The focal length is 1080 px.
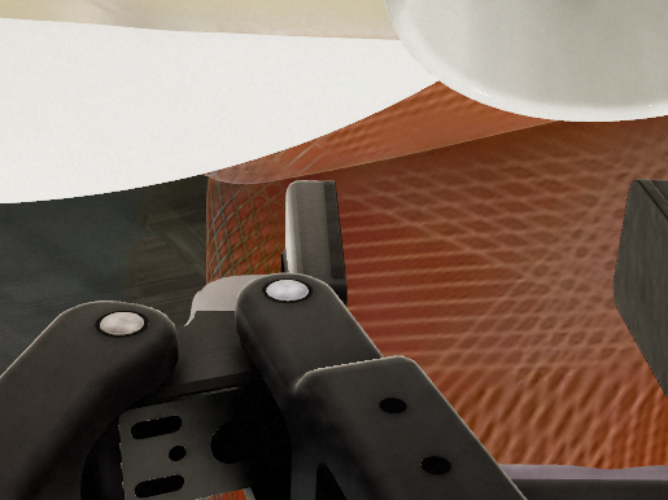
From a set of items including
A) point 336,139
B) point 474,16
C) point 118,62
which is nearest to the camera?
point 474,16

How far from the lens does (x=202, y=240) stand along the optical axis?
80.90 inches

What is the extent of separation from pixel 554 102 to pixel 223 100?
0.218m

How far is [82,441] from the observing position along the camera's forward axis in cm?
10.2

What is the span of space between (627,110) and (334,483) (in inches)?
5.52

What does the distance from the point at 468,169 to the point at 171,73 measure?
0.606 meters

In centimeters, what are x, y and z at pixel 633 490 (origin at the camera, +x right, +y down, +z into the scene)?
(2.7, 2.2, 9.8)

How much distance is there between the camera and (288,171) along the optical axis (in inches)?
39.58

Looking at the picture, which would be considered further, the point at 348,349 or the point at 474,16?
the point at 474,16

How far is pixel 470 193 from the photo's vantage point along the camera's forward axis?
3.176ft

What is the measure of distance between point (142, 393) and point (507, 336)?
80.8 centimetres

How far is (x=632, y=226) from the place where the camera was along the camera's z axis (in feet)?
0.546

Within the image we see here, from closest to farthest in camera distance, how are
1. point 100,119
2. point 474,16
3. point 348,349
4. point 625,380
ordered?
point 348,349
point 474,16
point 100,119
point 625,380

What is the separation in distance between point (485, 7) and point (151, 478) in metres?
0.137

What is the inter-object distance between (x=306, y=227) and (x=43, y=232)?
1934 millimetres

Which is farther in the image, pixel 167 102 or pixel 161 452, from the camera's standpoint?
pixel 167 102

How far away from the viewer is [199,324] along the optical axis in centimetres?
12.8

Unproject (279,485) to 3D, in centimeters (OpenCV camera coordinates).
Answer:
(-0.6, 2.8, 12.7)

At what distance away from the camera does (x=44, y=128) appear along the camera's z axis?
430mm

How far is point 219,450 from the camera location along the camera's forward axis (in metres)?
0.122

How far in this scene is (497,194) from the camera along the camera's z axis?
958 mm

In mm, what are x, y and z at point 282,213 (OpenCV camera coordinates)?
(-50, -35, 1031)

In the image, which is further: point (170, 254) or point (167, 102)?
point (170, 254)
